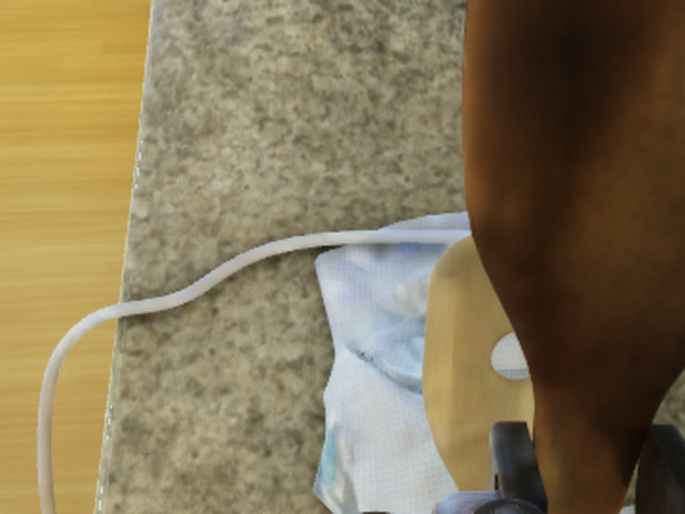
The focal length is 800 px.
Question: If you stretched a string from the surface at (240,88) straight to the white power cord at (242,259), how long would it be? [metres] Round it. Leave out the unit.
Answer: 0.15

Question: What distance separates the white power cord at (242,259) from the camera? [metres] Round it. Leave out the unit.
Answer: 0.51

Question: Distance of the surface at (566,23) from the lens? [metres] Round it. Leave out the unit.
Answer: 0.10

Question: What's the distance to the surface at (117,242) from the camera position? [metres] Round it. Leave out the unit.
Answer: 1.55

